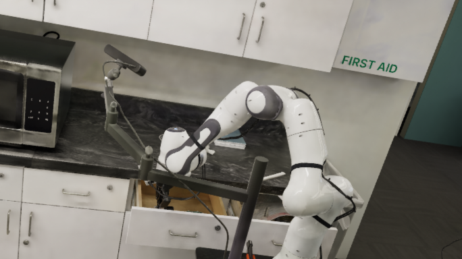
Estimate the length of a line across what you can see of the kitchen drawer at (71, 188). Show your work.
Physical size ≈ 40.9 cm
Edge pixels: (23, 183), (127, 195)
Apparent size = sqrt((127 - 23)^2 + (195 - 183)^2) = 105 px
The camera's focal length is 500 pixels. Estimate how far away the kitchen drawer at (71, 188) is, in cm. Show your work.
Distance from the camera = focal length * physical size / apparent size = 500 * 40.9 / 105 = 194.8 cm
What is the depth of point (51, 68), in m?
1.829
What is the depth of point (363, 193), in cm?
295.4
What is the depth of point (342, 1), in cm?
210.5
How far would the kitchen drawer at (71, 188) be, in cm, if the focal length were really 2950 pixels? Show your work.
Distance from the camera = focal length * physical size / apparent size = 2950 * 40.9 / 105 = 1149.1 cm
